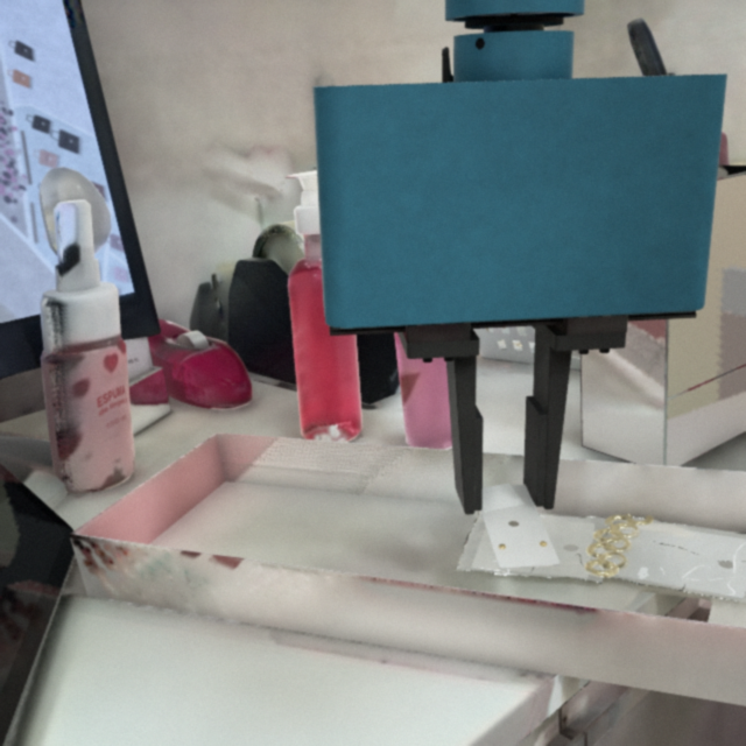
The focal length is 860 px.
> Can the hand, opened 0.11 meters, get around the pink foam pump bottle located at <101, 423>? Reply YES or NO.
YES
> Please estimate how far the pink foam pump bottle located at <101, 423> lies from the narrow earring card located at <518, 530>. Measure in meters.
0.257 meters
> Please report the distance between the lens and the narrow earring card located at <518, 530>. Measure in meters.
0.337 meters
